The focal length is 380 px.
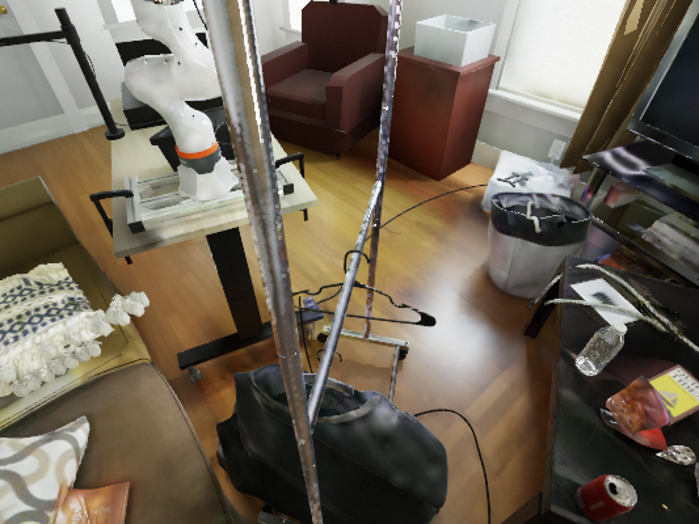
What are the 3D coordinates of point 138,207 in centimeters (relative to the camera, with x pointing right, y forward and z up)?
(-64.1, 112.1, 16.5)

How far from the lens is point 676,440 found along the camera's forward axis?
971 millimetres

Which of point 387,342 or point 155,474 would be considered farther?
point 387,342

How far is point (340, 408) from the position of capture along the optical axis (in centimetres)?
71.1

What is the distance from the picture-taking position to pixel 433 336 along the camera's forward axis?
171.0 cm

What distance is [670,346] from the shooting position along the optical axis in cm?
116.5

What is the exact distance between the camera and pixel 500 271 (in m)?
1.879

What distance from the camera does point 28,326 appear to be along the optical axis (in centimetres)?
98.1

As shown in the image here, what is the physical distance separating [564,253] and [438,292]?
56.5cm

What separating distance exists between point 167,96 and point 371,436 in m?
0.933

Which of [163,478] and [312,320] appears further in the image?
[312,320]

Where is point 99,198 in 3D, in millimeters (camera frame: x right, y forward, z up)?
(-762, 1118, 193)

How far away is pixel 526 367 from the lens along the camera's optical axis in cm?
160.3

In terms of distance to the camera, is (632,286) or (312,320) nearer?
(632,286)

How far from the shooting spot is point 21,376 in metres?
0.927

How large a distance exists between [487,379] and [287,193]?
1.086 metres

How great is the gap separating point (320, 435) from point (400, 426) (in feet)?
0.508
